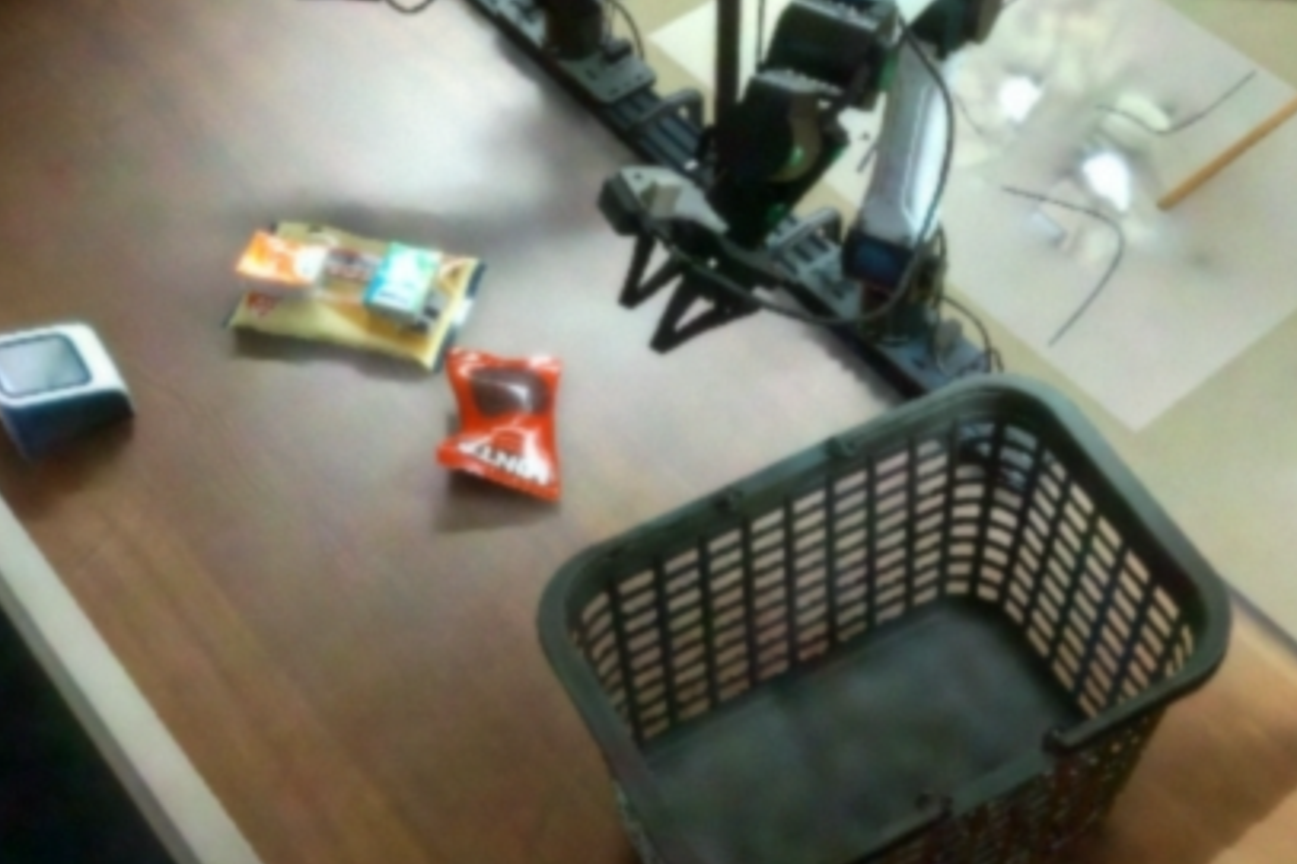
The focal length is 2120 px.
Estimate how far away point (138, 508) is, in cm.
184.6
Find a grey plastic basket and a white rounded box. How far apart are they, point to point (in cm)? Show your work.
Grey plastic basket: pixel (944, 744), depth: about 166.5 cm
White rounded box: pixel (81, 384), depth: about 185.5 cm
Difference across the image: about 78.6 cm
Depth difference = 185.5 - 166.5 = 19.0 cm
Total distance = sqrt(difference across the image^2 + depth difference^2) = sqrt(78.6^2 + 19.0^2) = 80.9 cm
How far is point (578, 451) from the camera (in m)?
1.90
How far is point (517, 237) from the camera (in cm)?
207.9
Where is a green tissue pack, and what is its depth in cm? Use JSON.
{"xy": [387, 294], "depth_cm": 195.4}
